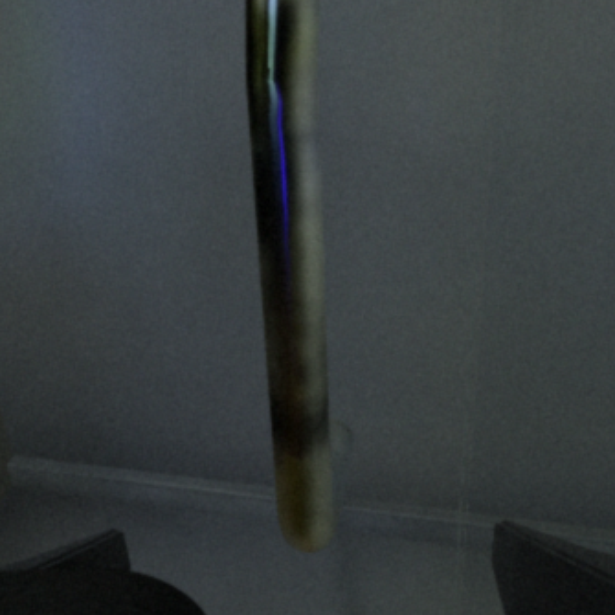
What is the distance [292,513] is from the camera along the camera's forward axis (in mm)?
256

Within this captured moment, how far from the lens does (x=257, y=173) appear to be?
0.195 meters

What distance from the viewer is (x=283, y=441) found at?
24.1cm

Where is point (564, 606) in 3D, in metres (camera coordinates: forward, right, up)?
(0.114, 0.037, -0.042)

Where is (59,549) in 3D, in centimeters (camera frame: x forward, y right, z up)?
(12.9, -4.1, -3.9)

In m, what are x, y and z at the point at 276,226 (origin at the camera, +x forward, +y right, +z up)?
(0.200, -0.009, 0.023)

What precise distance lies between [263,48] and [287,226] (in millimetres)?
48

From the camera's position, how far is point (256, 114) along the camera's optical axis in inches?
7.28

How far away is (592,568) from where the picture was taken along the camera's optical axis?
104 mm

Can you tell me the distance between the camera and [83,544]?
0.134m

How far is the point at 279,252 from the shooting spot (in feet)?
0.668

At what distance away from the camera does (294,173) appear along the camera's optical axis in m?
0.191

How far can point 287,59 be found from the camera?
6.88 inches
